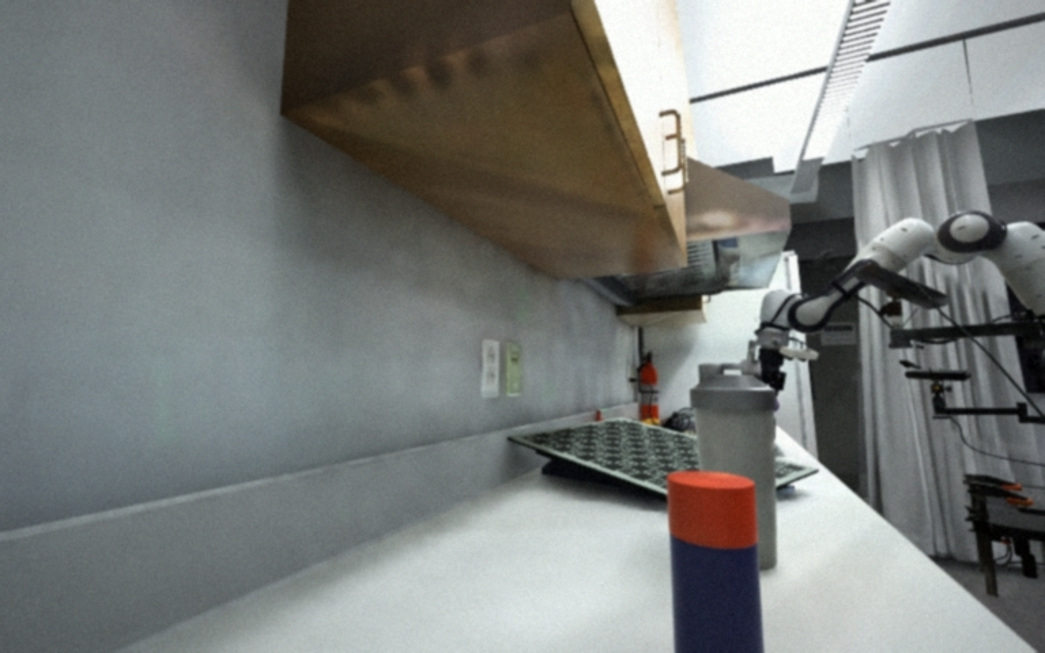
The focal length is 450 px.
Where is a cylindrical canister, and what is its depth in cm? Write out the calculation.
Position in the image: (716, 612)
Endpoints: (671, 564), (759, 560)
Size in the image = sqrt((759 - 671)^2 + (564 - 560)^2) = 88 px
Actual size ≈ 5.1 cm
Distance from the camera = focal length * actual size / size in the image = 450 * 5.1 / 88 = 26.1 cm
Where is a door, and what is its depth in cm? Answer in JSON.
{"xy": [632, 65], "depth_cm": 50.6}
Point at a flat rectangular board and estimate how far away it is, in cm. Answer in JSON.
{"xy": [615, 450], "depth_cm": 86.6}
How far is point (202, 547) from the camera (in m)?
0.38
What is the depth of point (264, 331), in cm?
46.5
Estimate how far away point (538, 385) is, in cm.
112.8
